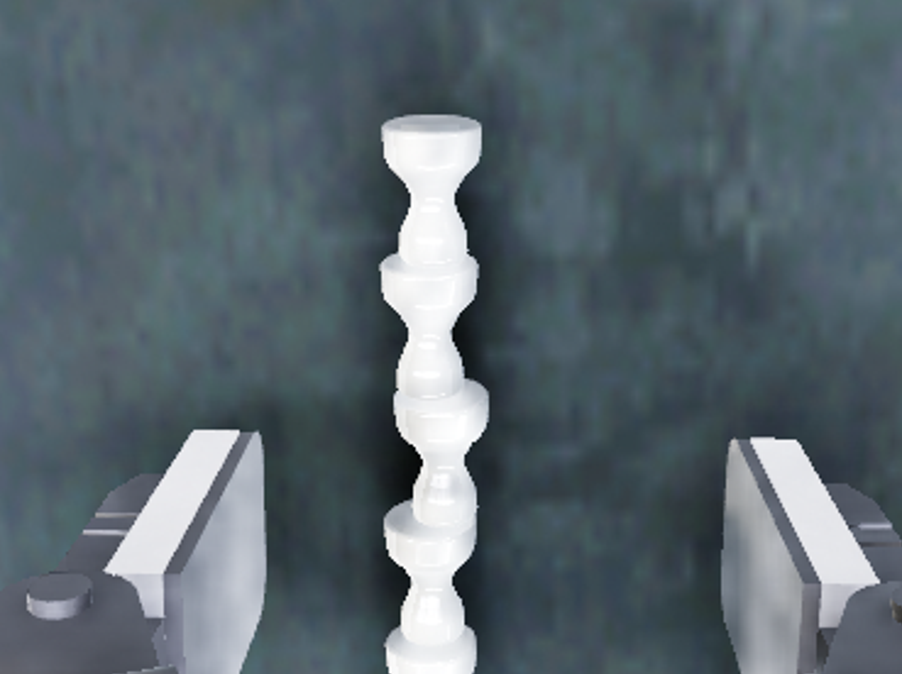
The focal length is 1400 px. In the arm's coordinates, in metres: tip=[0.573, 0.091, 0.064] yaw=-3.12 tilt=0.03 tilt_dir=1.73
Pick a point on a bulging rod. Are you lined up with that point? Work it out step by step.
Bulging rod: at (421, 641)
Spot straight below the gripper: (495, 460)
Offset right in the image ≈ -0.008 m
Offset up in the image ≈ -0.019 m
Image right, in the arm's axes = (cos(yaw), sin(yaw)) = (cos(-3.12), sin(-3.12)) = (-1.000, -0.022)
Image up, in the arm's axes = (-sin(yaw), cos(yaw)) = (0.022, -1.000)
Move = offset right * image right + offset up * image up = -0.008 * (-1.000, -0.022) + (-0.019) * (0.022, -1.000) = (0.008, 0.019) m
Target = tip + move = (0.573, 0.091) + (0.008, 0.019) = (0.581, 0.110) m
Length of the move = sqrt(0.008^2 + 0.019^2) = 0.021 m
Lined up (within 0.02 m)? 0.021 >= 0.02, so no
